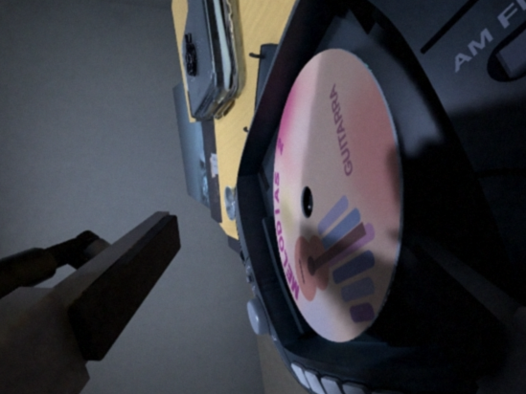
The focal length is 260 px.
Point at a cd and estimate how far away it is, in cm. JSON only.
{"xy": [336, 122], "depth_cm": 9.1}
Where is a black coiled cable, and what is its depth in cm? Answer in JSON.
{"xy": [192, 67], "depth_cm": 56.1}
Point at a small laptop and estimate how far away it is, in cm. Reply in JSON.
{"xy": [208, 44], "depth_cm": 47.3}
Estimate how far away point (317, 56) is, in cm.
10.2
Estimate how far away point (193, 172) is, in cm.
156.0
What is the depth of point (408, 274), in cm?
6.3
